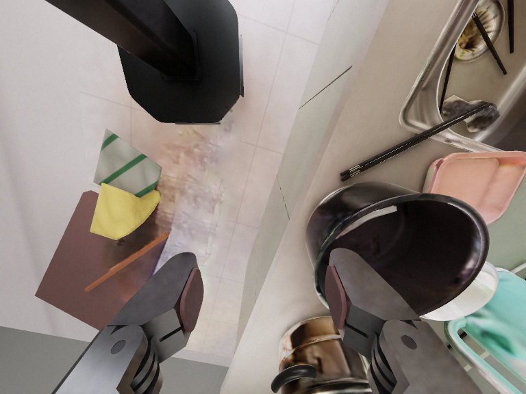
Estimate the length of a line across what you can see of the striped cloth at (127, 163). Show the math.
Real size ≈ 39.9 cm
Endpoints: (99, 155), (160, 174)
Size in the image = √((160 − 99)² + (174 − 155)²) = 64 px
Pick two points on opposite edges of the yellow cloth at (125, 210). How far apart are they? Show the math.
Real size ≈ 29.6 cm
Endpoints: (119, 238), (130, 192)
Size in the image = √((130 − 119)² + (238 − 192)²) = 47 px
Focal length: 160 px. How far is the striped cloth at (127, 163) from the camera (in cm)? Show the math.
Distance from the camera = focal length × real size ÷ size in the image = 160 × 39.9 ÷ 64 = 99.8 cm
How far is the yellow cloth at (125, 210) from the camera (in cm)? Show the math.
Distance from the camera = focal length × real size ÷ size in the image = 160 × 29.6 ÷ 47 = 100.8 cm
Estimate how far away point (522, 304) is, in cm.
30.2
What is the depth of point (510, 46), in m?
0.388
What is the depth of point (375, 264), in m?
0.355
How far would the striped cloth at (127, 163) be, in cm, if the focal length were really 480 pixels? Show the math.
Distance from the camera = focal length × real size ÷ size in the image = 480 × 39.9 ÷ 64 = 299.2 cm
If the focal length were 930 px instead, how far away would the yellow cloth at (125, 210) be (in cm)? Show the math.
Distance from the camera = focal length × real size ÷ size in the image = 930 × 29.6 ÷ 47 = 585.7 cm
